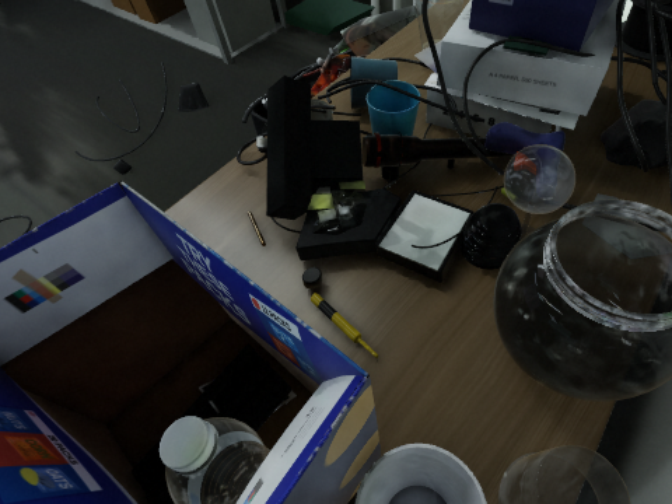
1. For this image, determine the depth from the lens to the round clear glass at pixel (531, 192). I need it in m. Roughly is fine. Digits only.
0.42
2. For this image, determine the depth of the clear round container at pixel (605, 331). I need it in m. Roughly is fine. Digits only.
0.31
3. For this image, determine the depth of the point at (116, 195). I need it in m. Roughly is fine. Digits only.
0.33
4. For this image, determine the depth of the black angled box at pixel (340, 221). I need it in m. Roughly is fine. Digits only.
0.54
